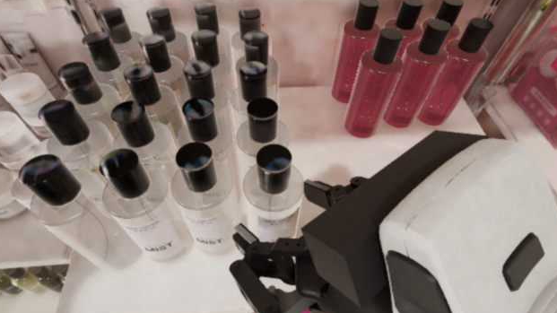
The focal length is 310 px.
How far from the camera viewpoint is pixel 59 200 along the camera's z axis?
239 millimetres

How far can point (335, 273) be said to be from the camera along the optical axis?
11.3cm

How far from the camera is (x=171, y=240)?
0.300 meters

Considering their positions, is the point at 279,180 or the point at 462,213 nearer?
the point at 462,213

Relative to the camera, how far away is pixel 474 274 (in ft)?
0.294

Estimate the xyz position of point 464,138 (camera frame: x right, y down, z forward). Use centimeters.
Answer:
(8.5, -0.8, 13.9)

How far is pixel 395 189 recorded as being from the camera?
0.122m

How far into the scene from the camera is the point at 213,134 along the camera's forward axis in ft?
0.941

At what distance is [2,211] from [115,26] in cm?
25.1

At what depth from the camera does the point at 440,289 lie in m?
0.089

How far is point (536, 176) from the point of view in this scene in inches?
4.20

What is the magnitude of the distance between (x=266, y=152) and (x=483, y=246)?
0.555 ft

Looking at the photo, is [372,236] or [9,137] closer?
[372,236]

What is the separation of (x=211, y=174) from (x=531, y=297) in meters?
0.204

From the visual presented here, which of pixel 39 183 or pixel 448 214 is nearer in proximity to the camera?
pixel 448 214

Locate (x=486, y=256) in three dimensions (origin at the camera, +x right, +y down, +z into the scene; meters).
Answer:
(0.063, 0.030, 0.092)

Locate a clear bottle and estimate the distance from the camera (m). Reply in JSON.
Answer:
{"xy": [210, 228], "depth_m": 0.280}

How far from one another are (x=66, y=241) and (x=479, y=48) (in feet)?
1.657
